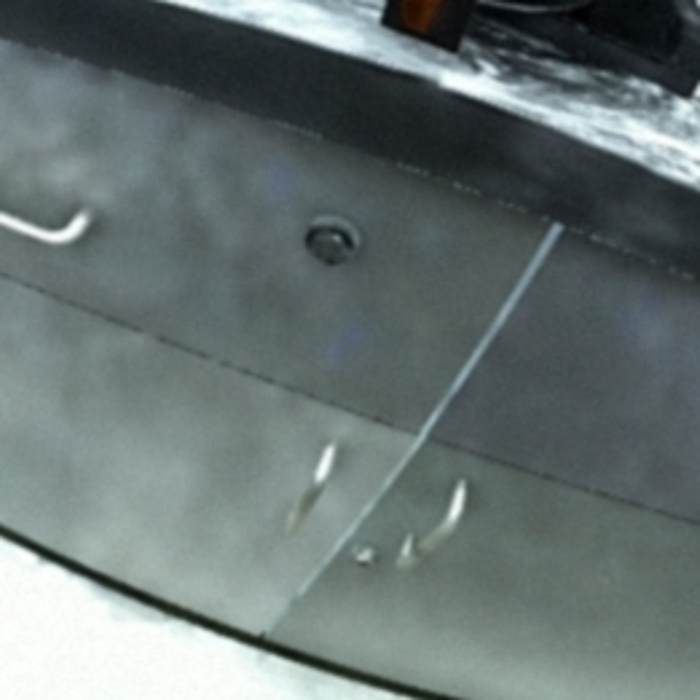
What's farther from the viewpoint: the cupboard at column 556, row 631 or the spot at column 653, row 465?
cupboard at column 556, row 631
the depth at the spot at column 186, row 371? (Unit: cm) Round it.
40
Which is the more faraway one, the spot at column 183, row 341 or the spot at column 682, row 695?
spot at column 682, row 695
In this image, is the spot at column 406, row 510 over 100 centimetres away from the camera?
no
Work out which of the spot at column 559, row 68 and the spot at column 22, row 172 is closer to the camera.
spot at column 559, row 68
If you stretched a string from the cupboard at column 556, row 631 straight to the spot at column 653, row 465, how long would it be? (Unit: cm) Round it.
30
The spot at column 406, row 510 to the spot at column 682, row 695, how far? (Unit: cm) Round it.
51
